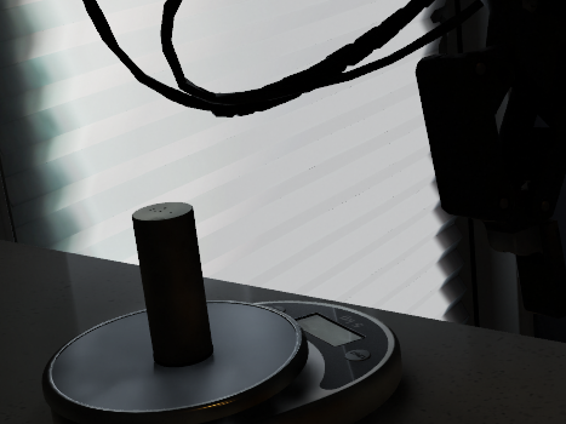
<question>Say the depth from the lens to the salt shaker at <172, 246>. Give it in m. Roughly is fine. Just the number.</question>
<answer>0.55</answer>
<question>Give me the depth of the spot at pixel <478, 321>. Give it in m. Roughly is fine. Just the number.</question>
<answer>2.00</answer>
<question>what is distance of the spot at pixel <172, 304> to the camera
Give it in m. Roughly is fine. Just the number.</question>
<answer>0.56</answer>
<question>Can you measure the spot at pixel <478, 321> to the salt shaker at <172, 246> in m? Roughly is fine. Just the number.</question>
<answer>1.52</answer>
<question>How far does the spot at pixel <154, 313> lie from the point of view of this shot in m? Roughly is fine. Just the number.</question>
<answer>0.57</answer>
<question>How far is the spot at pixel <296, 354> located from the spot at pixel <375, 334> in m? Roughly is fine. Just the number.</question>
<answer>0.08</answer>
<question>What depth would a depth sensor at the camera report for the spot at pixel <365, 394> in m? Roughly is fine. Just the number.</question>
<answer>0.57</answer>
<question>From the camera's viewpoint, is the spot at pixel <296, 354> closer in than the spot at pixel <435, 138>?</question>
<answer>no</answer>
